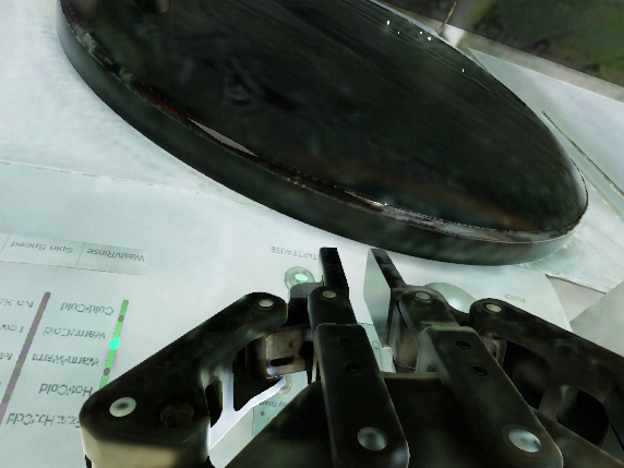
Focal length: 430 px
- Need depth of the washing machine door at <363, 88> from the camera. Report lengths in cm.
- 34.5 centimeters
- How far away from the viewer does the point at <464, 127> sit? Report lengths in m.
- 0.372 meters
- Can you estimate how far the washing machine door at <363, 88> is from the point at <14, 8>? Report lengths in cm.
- 28.6 centimeters
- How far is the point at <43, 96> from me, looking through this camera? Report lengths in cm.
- 26.7 centimeters
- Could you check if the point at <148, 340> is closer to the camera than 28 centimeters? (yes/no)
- yes
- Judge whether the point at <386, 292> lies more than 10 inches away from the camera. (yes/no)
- no
